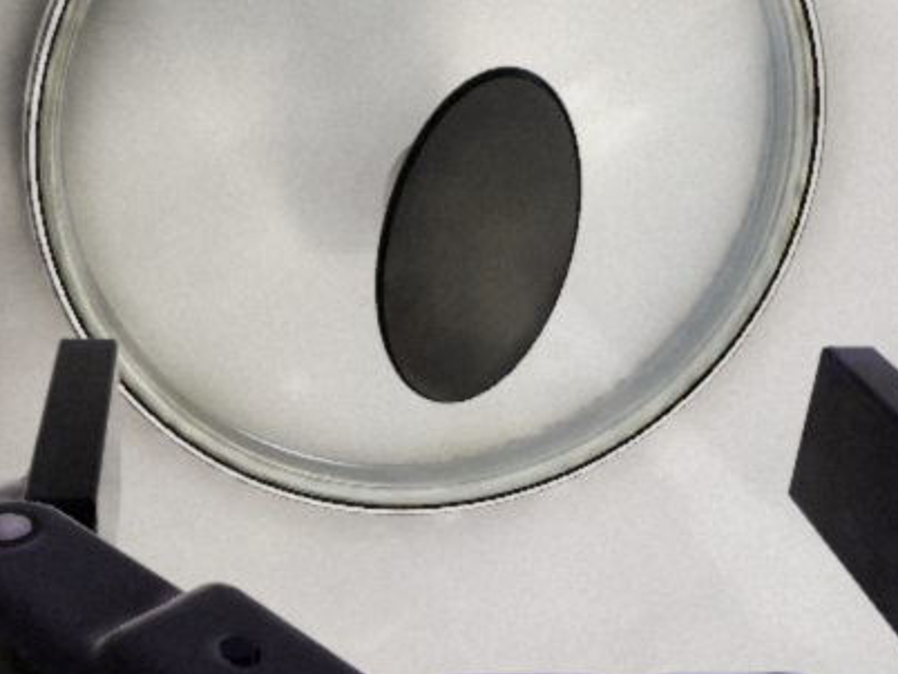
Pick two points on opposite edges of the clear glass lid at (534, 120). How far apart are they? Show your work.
Actual span ≈ 16.9 cm
Edges: (22, 120), (826, 120)
Span in pixels = 826 − 22 = 804 px
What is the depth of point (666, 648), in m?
0.35
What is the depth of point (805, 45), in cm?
26.9
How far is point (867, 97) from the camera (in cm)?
28.9
